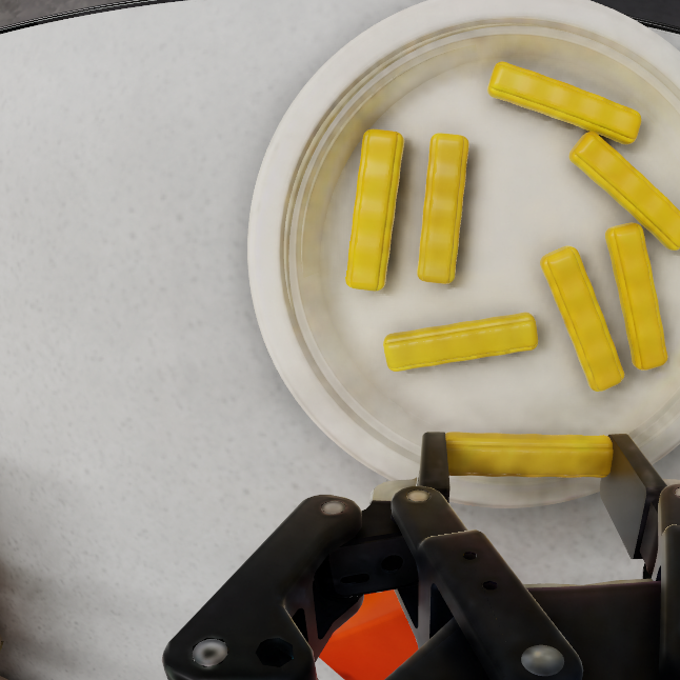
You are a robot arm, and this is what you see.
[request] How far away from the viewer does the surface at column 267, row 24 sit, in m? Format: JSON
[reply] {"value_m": 0.182}
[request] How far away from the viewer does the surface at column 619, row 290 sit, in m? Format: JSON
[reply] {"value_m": 0.179}
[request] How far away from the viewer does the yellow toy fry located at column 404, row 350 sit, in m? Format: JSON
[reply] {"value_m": 0.191}
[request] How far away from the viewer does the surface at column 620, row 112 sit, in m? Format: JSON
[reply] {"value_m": 0.160}
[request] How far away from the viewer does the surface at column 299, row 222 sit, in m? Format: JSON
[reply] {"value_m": 0.182}
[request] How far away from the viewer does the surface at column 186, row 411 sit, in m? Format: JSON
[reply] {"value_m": 0.224}
